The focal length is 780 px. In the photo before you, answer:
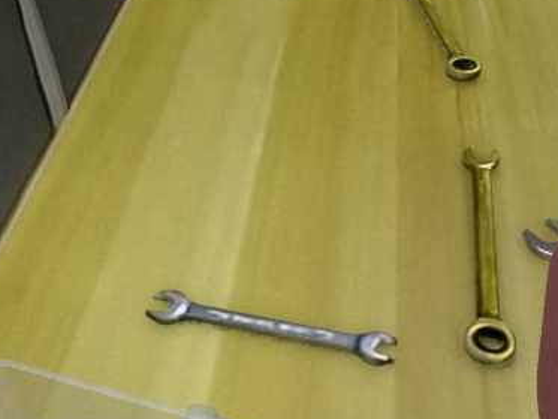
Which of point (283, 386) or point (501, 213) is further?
point (501, 213)

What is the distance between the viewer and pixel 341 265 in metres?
0.402

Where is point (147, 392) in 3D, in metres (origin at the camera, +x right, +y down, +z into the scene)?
(-0.059, 0.083, 0.346)

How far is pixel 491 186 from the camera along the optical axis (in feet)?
1.437

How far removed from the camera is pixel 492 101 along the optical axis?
51.0 cm

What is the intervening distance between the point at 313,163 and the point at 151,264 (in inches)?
4.72

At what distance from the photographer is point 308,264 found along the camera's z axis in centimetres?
40.4

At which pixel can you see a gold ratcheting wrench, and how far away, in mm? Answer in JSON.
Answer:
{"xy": [485, 328], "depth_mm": 357}

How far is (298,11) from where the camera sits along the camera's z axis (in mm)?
615

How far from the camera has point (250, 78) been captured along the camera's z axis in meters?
0.543

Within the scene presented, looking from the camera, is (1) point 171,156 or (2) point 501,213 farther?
(1) point 171,156

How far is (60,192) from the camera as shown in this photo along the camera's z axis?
45.7 centimetres

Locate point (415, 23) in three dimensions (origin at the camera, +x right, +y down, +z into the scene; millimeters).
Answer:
(102, -140, 592)

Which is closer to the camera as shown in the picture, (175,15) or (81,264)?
(81,264)

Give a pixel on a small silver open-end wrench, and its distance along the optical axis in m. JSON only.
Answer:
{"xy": [310, 332], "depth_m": 0.363}

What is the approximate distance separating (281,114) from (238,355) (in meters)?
0.198

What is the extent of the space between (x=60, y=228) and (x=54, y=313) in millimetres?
64

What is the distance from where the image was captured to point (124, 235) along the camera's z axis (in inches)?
16.77

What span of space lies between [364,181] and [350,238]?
1.93 inches
